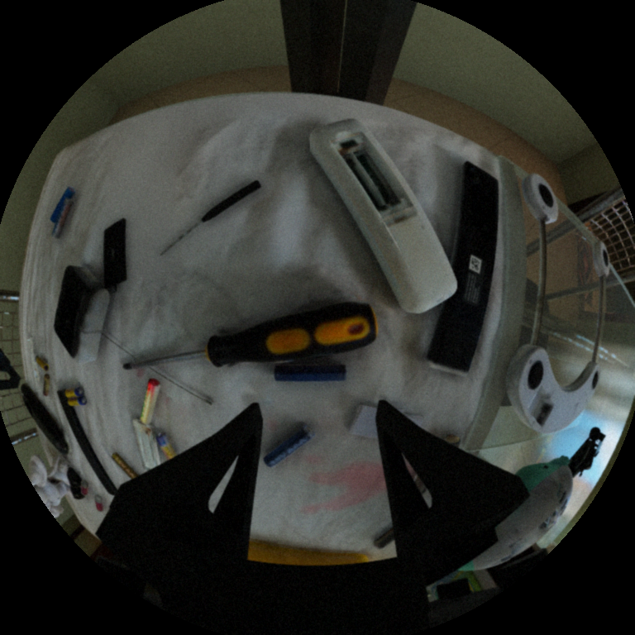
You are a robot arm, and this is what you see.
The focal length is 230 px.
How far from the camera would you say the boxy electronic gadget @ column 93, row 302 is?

About 11.4 cm from the camera.

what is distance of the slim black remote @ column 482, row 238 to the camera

12.5 cm from the camera.

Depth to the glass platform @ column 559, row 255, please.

13.3 cm, roughly.

